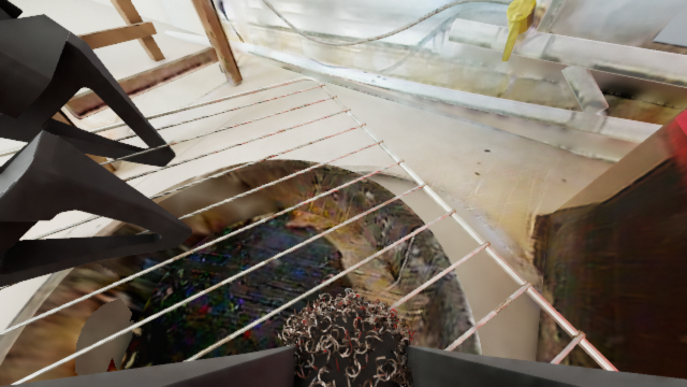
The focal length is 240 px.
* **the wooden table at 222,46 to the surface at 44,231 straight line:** 0.500 m
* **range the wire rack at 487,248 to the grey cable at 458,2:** 0.482 m
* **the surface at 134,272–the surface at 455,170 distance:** 0.508 m
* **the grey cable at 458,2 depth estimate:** 0.414 m
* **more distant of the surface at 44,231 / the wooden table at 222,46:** The wooden table at 222,46
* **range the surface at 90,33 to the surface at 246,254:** 0.734 m
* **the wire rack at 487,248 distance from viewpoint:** 0.122 m
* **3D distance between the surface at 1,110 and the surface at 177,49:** 0.956 m
